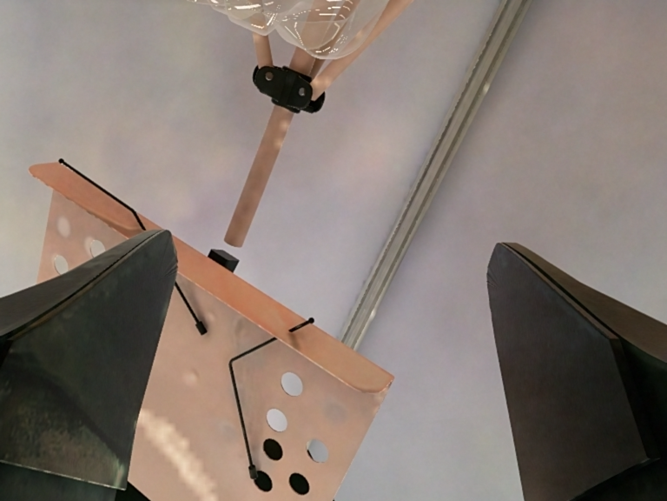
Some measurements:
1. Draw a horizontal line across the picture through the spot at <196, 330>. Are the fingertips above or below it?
above
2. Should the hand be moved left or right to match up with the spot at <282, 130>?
left
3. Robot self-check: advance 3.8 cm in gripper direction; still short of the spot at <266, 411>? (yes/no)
yes
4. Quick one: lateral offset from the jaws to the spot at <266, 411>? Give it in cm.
6.3 cm to the left
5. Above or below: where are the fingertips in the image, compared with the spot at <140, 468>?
above
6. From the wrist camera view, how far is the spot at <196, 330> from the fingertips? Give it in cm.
about 39.9 cm
